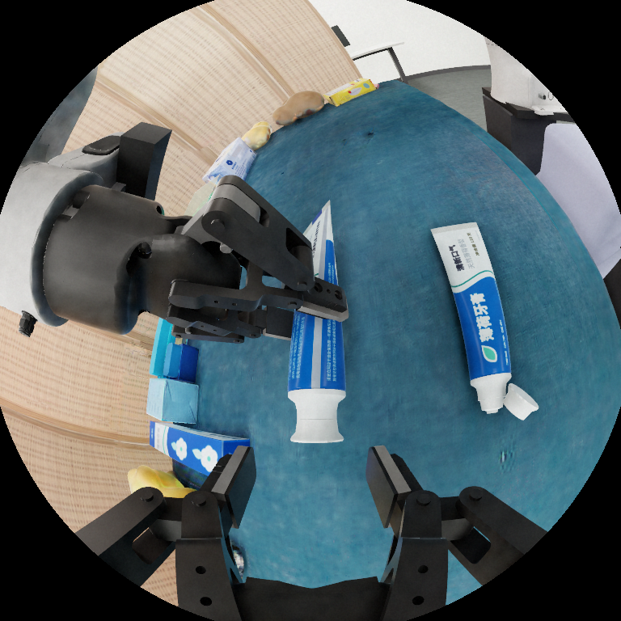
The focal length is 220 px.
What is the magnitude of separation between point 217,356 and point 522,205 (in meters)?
0.501

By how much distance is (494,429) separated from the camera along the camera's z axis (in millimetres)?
127

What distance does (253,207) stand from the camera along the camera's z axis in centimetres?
7.6

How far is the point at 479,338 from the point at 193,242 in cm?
19.6

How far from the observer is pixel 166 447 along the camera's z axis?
0.275 m

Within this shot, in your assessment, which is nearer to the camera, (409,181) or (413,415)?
(413,415)

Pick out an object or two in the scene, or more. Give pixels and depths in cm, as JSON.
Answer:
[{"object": "toothpaste tube", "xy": [473, 271], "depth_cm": 16.7}, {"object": "yellow package", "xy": [338, 99], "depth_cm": 51.3}, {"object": "light blue box", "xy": [161, 393], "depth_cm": 29.3}]

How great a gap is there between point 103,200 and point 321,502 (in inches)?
11.80

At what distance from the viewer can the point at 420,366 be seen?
0.187m

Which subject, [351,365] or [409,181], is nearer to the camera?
[351,365]

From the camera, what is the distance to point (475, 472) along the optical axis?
0.394ft

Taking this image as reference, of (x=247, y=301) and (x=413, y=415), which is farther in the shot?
(x=413, y=415)

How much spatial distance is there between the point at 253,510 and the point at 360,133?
71.5 cm

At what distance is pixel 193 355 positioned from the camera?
37.2 cm

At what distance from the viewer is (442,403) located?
164 mm

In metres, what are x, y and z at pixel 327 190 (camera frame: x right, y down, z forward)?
(0.031, -0.212, 0.355)

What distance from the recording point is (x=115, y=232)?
0.204ft

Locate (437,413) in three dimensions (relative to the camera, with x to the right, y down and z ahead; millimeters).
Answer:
(113, 92, 163)
